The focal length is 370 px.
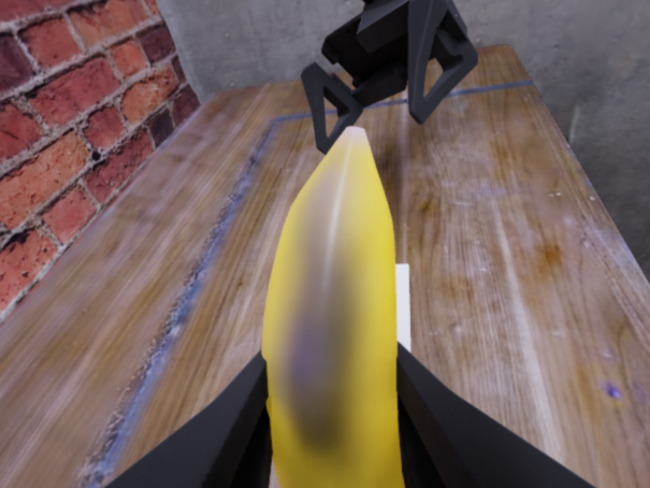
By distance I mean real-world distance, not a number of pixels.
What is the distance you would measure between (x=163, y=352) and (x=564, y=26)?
95.0cm

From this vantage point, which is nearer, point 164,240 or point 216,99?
point 164,240

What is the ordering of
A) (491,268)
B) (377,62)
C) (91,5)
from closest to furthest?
(377,62)
(491,268)
(91,5)

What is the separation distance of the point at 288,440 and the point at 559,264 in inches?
14.42

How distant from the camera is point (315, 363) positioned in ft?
0.28

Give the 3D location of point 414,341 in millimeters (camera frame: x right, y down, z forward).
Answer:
(82, 90, 343)

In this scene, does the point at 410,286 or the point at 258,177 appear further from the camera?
the point at 258,177

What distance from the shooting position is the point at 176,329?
41.7 cm

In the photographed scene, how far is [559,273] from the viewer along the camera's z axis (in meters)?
0.36

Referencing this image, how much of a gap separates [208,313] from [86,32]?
54.7cm

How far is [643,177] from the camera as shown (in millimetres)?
946

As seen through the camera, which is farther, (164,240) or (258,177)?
(258,177)

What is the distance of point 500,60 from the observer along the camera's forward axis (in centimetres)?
74.2

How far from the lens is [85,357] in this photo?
0.42 metres

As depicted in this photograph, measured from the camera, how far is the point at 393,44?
31.0 centimetres

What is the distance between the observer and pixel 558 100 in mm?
860

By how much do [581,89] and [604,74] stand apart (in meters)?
0.05

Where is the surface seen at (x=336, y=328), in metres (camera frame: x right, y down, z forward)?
(0.003, 0.019, 0.085)

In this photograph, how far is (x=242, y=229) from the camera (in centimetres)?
52.4

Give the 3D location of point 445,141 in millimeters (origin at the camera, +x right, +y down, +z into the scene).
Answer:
(187, -160, 573)

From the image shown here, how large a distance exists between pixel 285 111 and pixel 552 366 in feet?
2.24

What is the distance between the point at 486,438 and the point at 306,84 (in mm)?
317

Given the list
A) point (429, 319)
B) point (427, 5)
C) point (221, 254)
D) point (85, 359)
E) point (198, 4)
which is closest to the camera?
point (427, 5)
